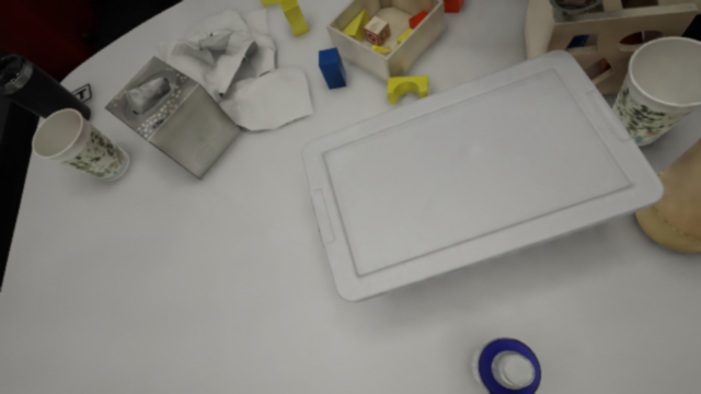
depth at the black tumbler near (x=38, y=96): 67.6 centimetres
the paper cup near (x=81, y=138)–the spot at pixel (x=406, y=18) distance: 55.4 centimetres
the paper cup near (x=81, y=138) depth: 60.2 centimetres
closest to lens, the white plastic bin lid near (x=397, y=211) or the tissue box near (x=186, y=137): the white plastic bin lid
